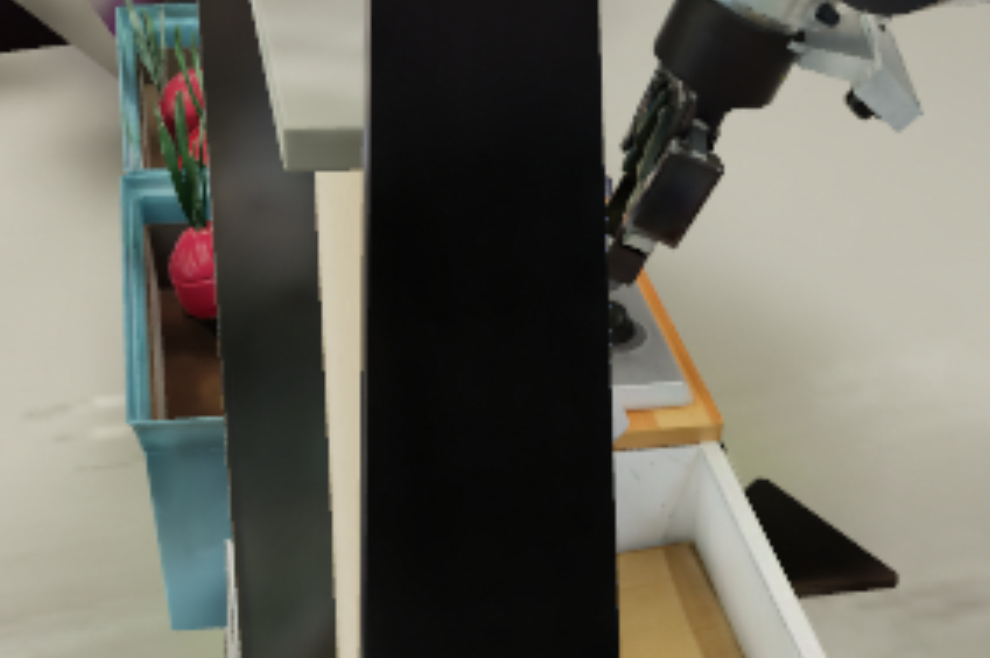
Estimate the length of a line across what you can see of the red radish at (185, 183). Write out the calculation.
Real size ≈ 11.2 cm
Opposite edges: (177, 91), (197, 318)
Apparent size = sqrt((197 - 177)^2 + (318 - 91)^2) = 228 px
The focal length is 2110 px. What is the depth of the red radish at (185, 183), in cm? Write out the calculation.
Depth = focal length * real size / apparent size = 2110 * 11.2 / 228 = 103.6 cm
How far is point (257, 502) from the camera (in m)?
0.80
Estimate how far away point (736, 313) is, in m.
2.55
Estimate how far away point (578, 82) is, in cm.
36.6
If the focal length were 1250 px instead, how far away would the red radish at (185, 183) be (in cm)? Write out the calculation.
Depth = focal length * real size / apparent size = 1250 * 11.2 / 228 = 61.4 cm
